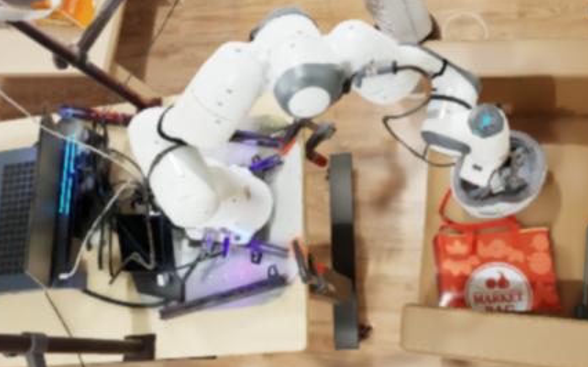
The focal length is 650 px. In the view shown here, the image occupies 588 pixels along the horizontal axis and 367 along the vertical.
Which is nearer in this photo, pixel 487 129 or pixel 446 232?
pixel 487 129

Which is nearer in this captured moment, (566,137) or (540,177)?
(540,177)

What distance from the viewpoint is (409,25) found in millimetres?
1834

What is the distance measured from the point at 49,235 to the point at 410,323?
33.61 inches

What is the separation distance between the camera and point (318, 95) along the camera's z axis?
3.440 feet

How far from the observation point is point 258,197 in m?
1.502

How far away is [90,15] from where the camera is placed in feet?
7.538

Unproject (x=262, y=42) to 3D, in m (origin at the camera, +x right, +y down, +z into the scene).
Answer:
(-0.052, -0.238, 1.111)

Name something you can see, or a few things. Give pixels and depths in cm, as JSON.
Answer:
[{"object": "laptop computer", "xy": [32, 251], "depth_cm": 140.0}, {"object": "orange bag", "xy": [486, 284], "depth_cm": 160.7}]

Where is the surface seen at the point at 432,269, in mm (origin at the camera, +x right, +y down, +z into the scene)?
(363, 226, 1692)

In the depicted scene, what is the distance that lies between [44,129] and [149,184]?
332 millimetres

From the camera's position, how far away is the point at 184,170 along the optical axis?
3.951 ft

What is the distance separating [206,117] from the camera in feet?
3.675

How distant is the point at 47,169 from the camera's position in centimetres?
151.9

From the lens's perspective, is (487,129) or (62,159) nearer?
(487,129)

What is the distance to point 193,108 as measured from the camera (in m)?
1.122

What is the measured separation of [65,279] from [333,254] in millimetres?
862

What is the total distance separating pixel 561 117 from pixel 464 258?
46.7 centimetres
